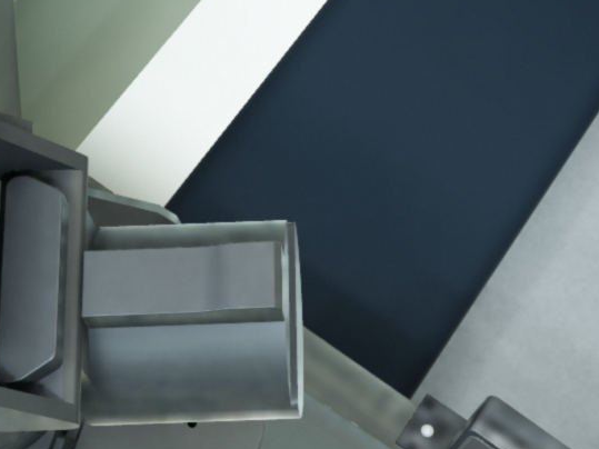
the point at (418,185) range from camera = 832 mm
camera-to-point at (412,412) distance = 645 mm
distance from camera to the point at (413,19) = 873 mm
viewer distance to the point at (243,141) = 827 mm
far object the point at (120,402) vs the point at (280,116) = The point at (280,116)
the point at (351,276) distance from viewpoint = 805 mm
